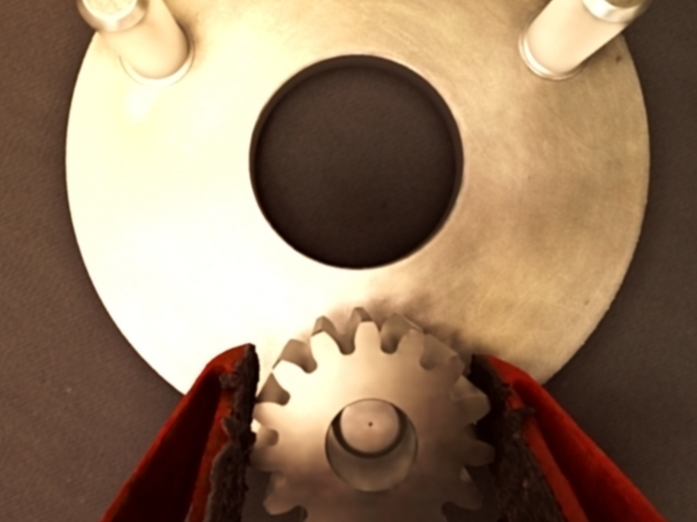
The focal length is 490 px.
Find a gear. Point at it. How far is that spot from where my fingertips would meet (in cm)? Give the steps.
Where the fingertips would meet: pixel (364, 378), depth ≈ 10.4 cm
Gear: pixel (441, 451), depth ≈ 8.3 cm
Ahead = object depth - fingertip depth = 8.3 - 10.4 = -2.1 cm
Right of the fingertips ≈ 1.1 cm
Down from the fingertips ≈ 0.8 cm
Total distance = √(ahead² + right² + down²) = √((-2.1)² + 1.1² + 0.8²) = 2.5 cm
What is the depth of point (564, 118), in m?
0.115
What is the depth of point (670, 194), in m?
0.123
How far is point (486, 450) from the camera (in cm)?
8.3
